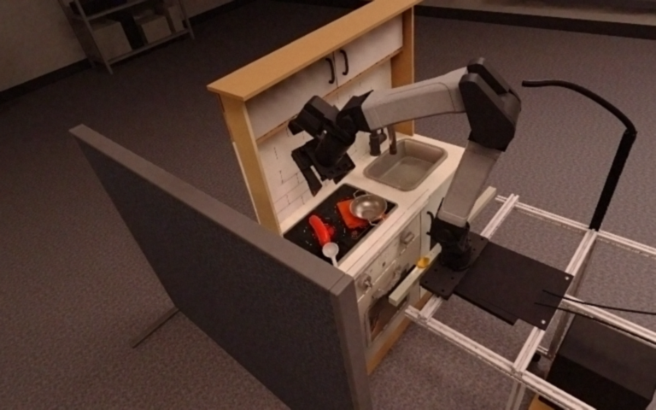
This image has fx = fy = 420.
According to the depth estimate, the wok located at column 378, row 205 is 43.9in from the camera.
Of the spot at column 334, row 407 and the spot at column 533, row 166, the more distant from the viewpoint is the spot at column 533, row 166.
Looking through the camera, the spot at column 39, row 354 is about 66.9in away.
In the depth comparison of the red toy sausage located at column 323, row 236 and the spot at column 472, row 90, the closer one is the spot at column 472, row 90.
